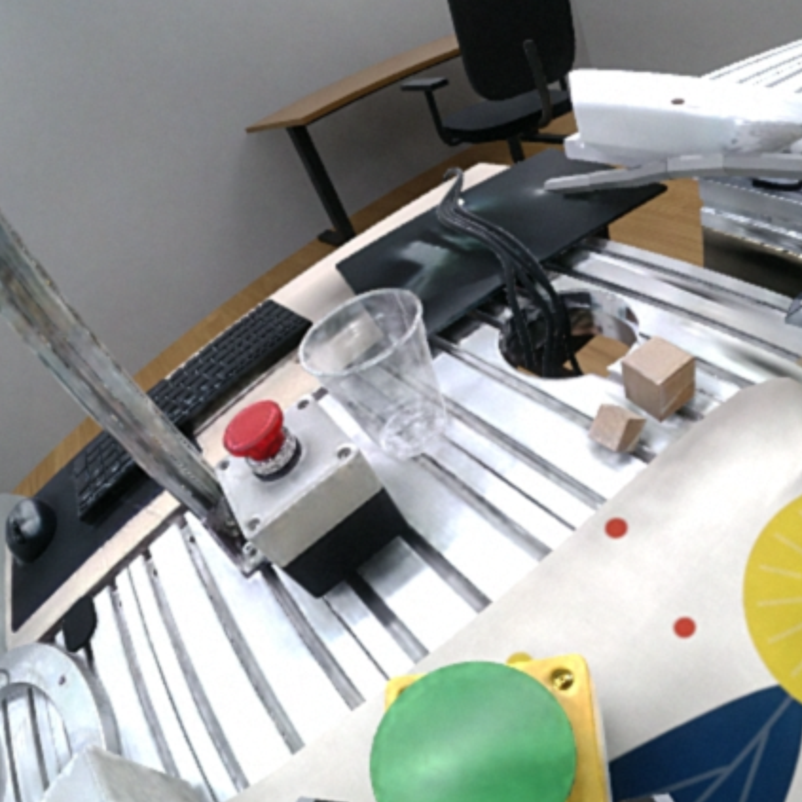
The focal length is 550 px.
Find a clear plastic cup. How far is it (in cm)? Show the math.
Pixel: (359, 347)
Edges: (336, 307), (447, 424)
Span in pixels = √((447 − 336)² + (424 − 307)²) = 161 px
Physical span ≈ 10.2 cm
Depth = focal length × physical span / span in pixels = 550 × 10.2 / 161 = 34.8 cm
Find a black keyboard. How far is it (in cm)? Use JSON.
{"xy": [249, 342], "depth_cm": 48.5}
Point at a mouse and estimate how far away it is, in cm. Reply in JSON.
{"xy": [33, 529], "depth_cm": 39.2}
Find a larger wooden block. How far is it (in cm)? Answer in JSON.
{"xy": [651, 370], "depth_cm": 28.9}
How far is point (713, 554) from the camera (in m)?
0.239
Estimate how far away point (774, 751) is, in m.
0.172
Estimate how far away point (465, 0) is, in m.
1.300
